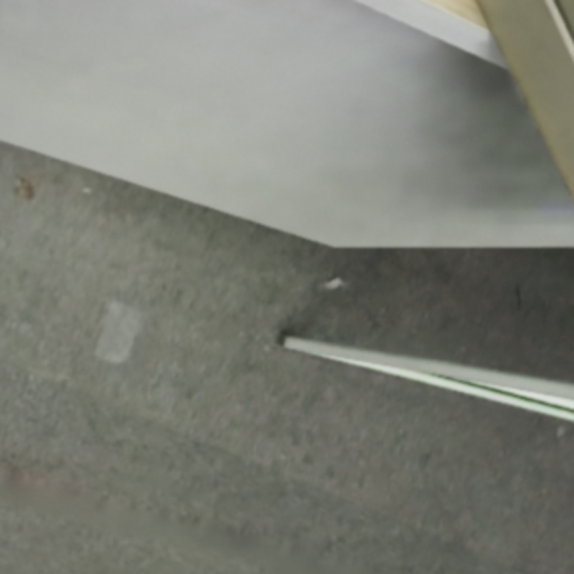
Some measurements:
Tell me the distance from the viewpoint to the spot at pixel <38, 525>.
4.2 feet
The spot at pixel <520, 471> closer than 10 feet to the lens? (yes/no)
yes
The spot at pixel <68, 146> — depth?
3.6 feet
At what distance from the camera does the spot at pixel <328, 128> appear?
2.5 feet
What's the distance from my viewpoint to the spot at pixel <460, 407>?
5.1 feet
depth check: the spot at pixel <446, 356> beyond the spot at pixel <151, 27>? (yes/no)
yes
